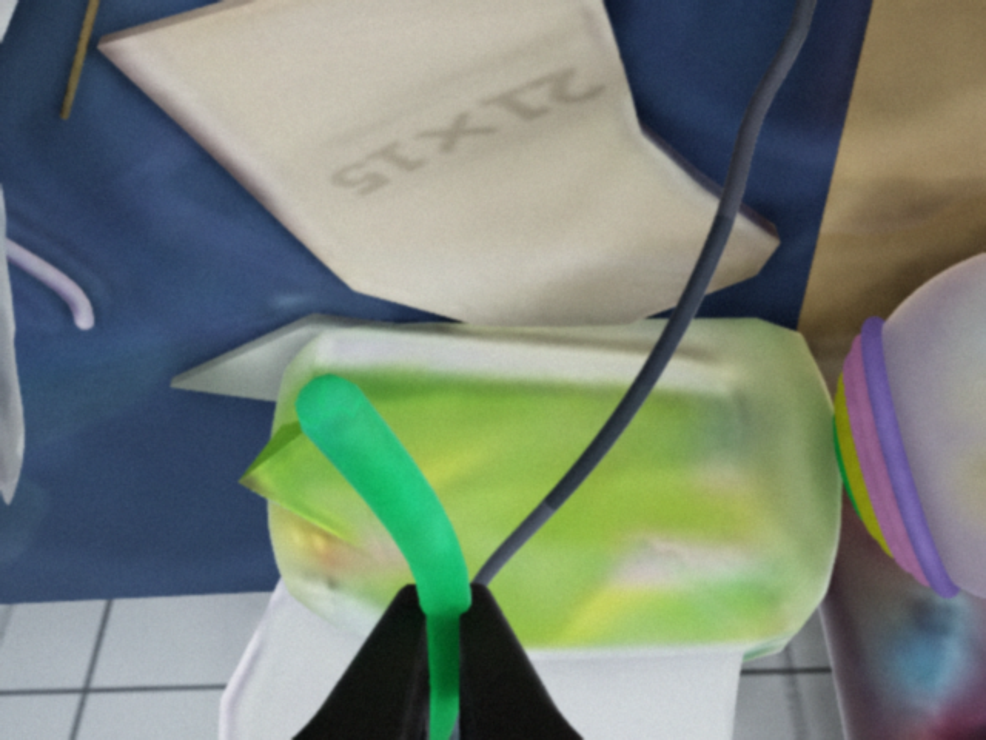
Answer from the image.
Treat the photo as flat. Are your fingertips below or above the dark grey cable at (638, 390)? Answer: Below
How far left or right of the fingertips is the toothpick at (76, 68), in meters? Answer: Left by 0.091 m
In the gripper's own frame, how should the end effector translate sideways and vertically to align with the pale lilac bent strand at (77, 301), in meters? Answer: Left by 0.114 m, down by 0.038 m
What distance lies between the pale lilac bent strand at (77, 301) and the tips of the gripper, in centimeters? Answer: 22.0 cm
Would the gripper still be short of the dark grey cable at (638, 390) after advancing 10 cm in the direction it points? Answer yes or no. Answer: No
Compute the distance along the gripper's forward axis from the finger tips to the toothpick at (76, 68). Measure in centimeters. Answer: 15.7 cm
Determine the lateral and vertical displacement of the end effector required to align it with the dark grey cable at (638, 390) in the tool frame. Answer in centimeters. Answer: Right by 3.8 cm, down by 1.5 cm
